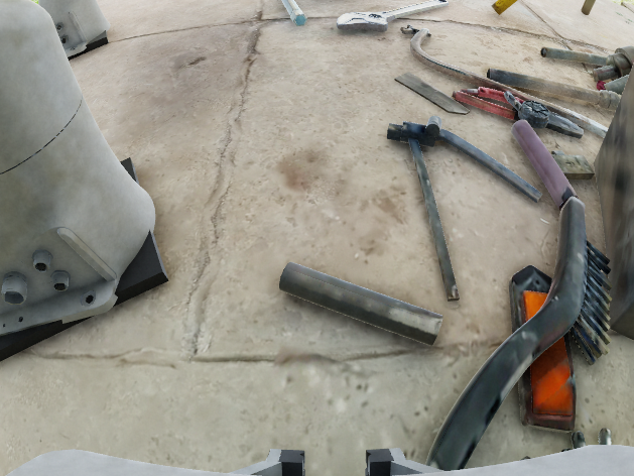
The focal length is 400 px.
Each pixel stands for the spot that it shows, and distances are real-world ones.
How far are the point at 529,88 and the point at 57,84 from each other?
1.890ft

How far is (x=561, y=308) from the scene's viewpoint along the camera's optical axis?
26.2cm

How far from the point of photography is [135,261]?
32.4 centimetres

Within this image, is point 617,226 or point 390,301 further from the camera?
point 617,226

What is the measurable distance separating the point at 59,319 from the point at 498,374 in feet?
1.154

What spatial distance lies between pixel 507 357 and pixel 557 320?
56 mm

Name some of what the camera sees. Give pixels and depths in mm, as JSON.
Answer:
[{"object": "dark short pipe", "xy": [389, 318], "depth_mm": 283}, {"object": "black wire brush", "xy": [483, 403], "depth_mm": 230}, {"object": "red handled pliers", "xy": [494, 109], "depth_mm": 460}]

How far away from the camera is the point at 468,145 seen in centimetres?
41.5

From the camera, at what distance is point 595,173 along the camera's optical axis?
405 millimetres

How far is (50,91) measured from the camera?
20.7 cm

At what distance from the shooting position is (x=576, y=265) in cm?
28.5

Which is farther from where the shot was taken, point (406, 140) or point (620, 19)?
point (620, 19)

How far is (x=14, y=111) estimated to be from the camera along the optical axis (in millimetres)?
187

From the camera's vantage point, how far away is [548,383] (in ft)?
0.826

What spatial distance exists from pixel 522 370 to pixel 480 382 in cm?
3.4

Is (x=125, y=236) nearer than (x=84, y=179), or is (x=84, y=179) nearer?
(x=84, y=179)

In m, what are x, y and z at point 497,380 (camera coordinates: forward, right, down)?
(0.237, 0.122, 0.096)

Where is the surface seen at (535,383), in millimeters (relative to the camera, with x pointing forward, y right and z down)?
(253, 165, 109)
